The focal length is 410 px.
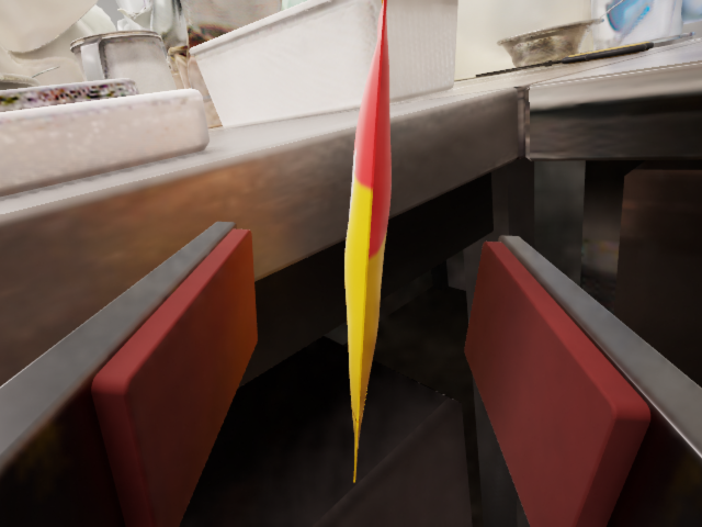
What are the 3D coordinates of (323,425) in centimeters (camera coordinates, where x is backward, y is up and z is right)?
(-37.7, -14.8, -2.5)

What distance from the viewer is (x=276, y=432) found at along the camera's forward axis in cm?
37.9

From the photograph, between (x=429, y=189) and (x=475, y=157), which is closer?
(x=429, y=189)

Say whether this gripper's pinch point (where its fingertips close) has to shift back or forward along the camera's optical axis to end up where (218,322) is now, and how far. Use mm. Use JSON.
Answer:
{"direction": "back", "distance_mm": 20}

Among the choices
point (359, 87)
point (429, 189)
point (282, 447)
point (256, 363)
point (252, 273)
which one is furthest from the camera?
point (282, 447)

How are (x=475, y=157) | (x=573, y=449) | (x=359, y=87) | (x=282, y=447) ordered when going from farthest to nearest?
(x=282, y=447) → (x=359, y=87) → (x=475, y=157) → (x=573, y=449)

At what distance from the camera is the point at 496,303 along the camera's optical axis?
6.3 cm

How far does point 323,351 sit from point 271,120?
10.37 inches

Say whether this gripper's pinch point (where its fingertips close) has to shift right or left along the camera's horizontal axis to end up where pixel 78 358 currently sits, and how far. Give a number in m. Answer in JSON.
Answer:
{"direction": "left", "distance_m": 0.026}

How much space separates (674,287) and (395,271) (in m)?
0.16

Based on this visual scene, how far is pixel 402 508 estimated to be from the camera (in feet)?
1.14

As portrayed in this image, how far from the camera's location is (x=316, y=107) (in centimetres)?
33.4

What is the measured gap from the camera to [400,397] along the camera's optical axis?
39.2 centimetres

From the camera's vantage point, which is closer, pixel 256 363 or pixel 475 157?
pixel 256 363

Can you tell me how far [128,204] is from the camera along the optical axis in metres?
0.10

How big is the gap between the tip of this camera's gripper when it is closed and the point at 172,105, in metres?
0.12

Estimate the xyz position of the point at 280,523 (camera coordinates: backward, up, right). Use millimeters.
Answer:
(-295, -186, -51)

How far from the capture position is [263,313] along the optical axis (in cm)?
16.0

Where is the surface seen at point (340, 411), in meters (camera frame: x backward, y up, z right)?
(-0.390, -0.140, -0.010)

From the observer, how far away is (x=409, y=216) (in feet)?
0.68

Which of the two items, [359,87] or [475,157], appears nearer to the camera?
[475,157]

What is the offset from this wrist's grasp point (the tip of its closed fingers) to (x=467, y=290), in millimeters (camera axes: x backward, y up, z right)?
(-253, -16, 91)

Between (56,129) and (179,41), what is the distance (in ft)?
1.90

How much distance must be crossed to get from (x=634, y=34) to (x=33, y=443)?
2.553 ft

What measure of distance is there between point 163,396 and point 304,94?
1.086ft

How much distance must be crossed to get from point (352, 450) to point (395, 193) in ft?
0.83

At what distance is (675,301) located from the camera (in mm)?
231
